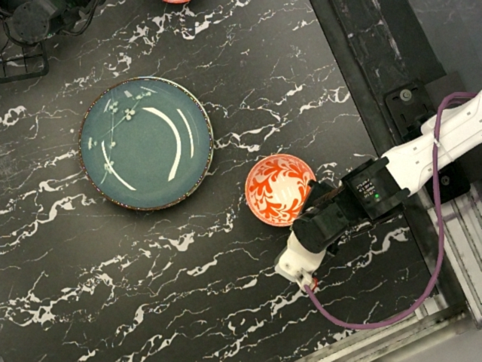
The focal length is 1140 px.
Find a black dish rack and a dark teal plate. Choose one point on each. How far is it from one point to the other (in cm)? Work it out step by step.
Black dish rack: at (44, 56), depth ~ 182.0 cm
Dark teal plate: at (132, 164), depth ~ 183.6 cm
Offset across the image ~ 22.0 cm
Depth offset = 183.6 - 182.0 = 1.6 cm
Distance = sqrt(offset across the image**2 + depth offset**2) = sqrt(22.0**2 + 1.6**2) = 22.1 cm
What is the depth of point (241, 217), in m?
1.878
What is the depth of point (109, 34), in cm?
188.6
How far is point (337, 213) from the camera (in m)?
1.576
